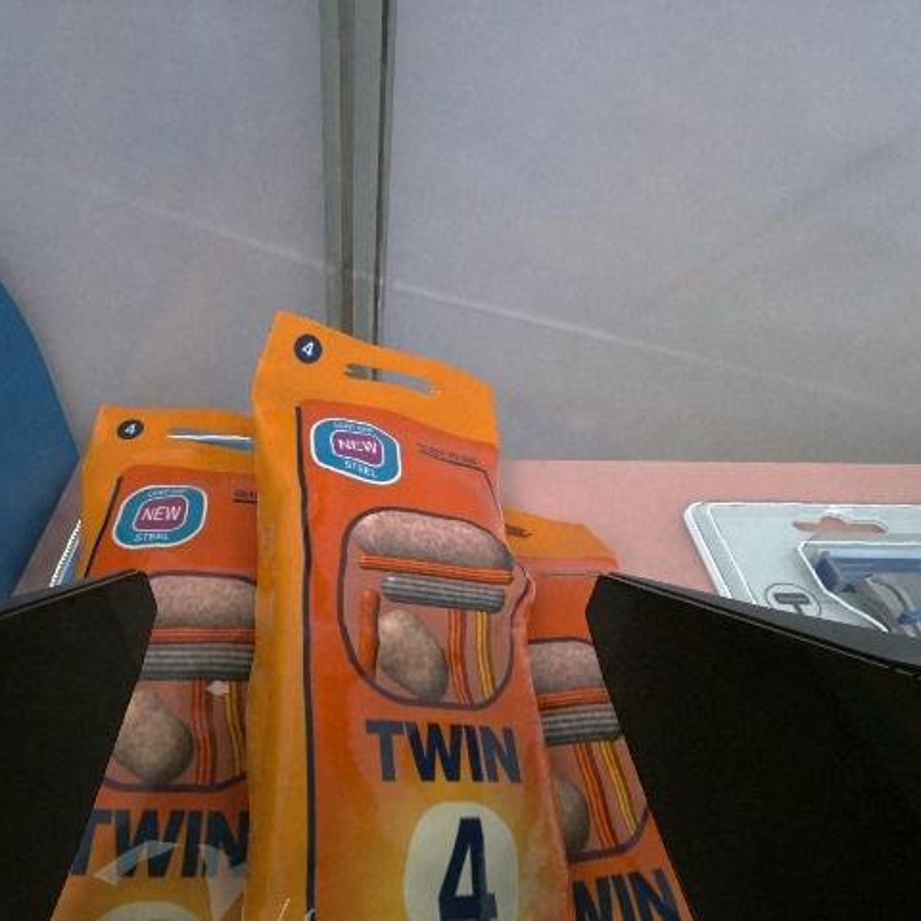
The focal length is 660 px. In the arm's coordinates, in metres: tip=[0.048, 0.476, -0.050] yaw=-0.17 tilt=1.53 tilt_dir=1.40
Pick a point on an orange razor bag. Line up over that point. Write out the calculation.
Orange razor bag: at (394, 572)
Where the gripper would land: (370, 624)
Offset right in the picture ≈ 0.006 m
Offset up in the picture ≈ 0.015 m
Picture right, in the arm's axes = (cos(yaw), sin(yaw)) = (cos(-0.17), sin(-0.17)) = (0.986, -0.169)
Picture up, in the arm's axes = (-sin(yaw), cos(yaw)) = (0.169, 0.986)
Move = offset right * picture right + offset up * picture up = 0.006 * (0.986, -0.169) + 0.015 * (0.169, 0.986) = (0.008, 0.014) m
New position = tip + move = (0.048, 0.476) + (0.008, 0.014) = (0.056, 0.490) m
Distance to move = sqrt(0.008^2 + 0.014^2) = 0.016 m
Lined up before moving (within 0.02 m)? 0.016 < 0.02, so yes
